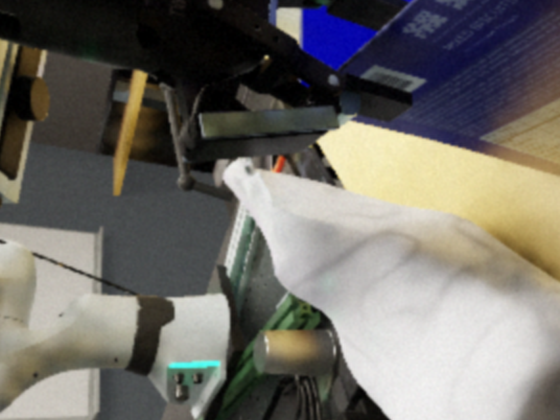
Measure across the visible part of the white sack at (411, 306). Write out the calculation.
True span ≈ 16.6 cm
Edge pixels: (360, 383), (469, 220)
Apparent span = √((469 - 360)² + (383 - 220)²) = 196 px
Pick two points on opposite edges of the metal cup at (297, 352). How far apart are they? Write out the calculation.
True span ≈ 10.3 cm
Edge pixels: (253, 352), (335, 352)
Apparent span = 335 - 253 = 82 px
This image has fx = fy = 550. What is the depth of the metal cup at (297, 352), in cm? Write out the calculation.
Depth = focal length · true span / apparent span = 550 · 10.3 / 82 = 69.1 cm
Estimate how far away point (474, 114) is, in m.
0.335
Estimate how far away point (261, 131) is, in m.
0.215
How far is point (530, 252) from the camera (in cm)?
45.7
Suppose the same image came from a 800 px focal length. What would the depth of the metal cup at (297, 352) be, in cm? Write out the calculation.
Depth = focal length · true span / apparent span = 800 · 10.3 / 82 = 100.5 cm
